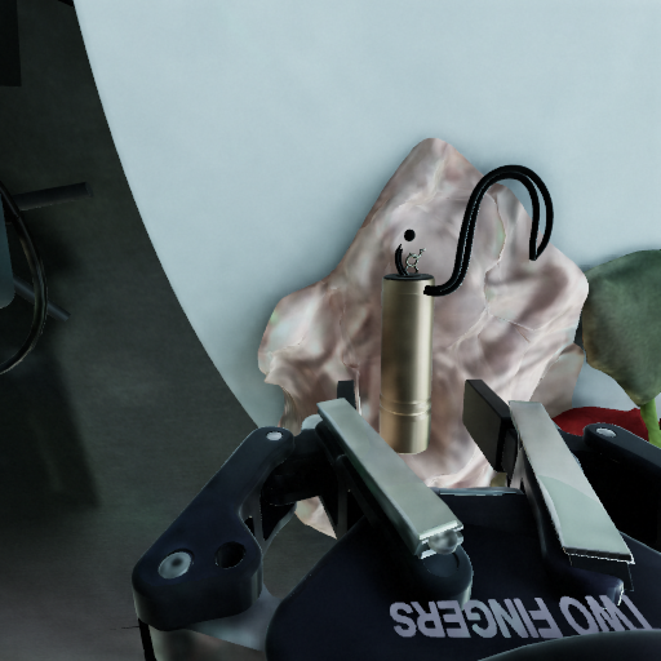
Operator: Depth comparison between the surface at (630,606) and the surface at (615,482): which is farther? Reply in plain English.
Robot: Of the surface at (630,606) and the surface at (615,482), the one sitting further away is the surface at (615,482).
Operator: Find the distance between the surface at (111,338) and the camera. A rough figure will do. Reply in plain English.
Robot: In camera coordinates, the surface at (111,338) has a depth of 114 cm.
Operator: In this picture, how far from the camera is the surface at (152,398)? A rough figure will do. Reply in plain English.
Robot: In camera coordinates, the surface at (152,398) has a depth of 125 cm.
Operator: How far off is the surface at (280,628) from whoever took this picture? A rough figure will do. Reply in plain English.
Robot: The estimated depth of the surface at (280,628) from the camera is 6 cm.
Operator: What depth does the camera see the surface at (138,509) at? A rough figure will do. Reply in plain English.
Robot: In camera coordinates, the surface at (138,509) has a depth of 157 cm.
